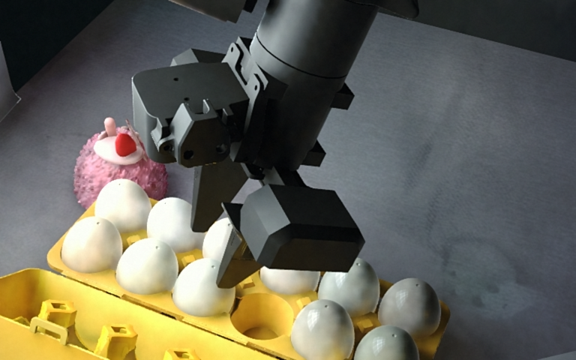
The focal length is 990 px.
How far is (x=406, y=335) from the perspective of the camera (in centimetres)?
61.0

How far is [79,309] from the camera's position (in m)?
0.661

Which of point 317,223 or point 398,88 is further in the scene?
point 398,88

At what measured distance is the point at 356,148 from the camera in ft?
2.764

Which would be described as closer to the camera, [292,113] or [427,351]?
[292,113]

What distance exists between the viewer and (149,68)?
91.3cm

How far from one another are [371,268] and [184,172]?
8.31 inches

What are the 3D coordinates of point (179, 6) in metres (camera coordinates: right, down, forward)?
(-0.109, -0.175, 1.002)

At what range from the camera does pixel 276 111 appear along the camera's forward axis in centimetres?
54.8

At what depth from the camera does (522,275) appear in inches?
29.02

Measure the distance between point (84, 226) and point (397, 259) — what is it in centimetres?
23.3

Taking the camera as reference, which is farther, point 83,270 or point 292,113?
point 83,270

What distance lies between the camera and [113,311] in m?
0.654

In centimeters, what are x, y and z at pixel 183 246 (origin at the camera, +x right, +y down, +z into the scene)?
(-7.2, 4.6, 68.7)

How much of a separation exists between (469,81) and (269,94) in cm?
43.7

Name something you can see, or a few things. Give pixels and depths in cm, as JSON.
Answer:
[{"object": "white egg", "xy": [320, 328], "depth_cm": 61.4}]

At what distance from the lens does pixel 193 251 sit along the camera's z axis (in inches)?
27.20

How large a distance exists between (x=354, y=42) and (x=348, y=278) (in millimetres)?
178
